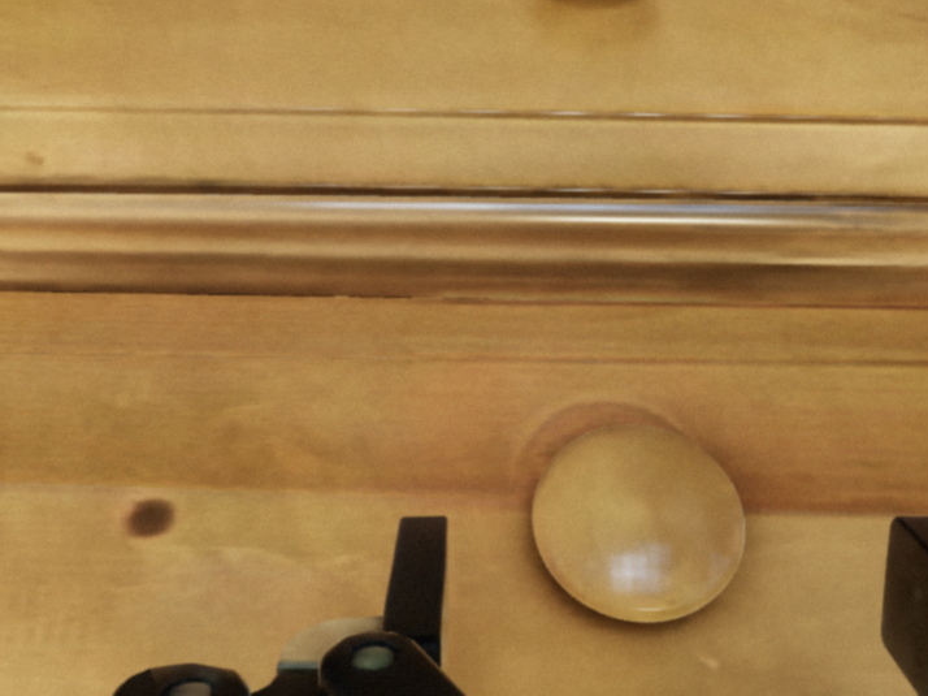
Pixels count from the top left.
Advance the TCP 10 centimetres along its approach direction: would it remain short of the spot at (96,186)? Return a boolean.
true
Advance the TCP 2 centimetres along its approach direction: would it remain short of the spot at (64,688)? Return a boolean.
true
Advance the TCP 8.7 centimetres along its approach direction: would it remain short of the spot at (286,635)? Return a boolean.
false
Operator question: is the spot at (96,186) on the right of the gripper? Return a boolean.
false
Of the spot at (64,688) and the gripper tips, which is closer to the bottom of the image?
the spot at (64,688)
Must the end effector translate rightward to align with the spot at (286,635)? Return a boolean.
false
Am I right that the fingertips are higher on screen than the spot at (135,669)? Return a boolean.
true
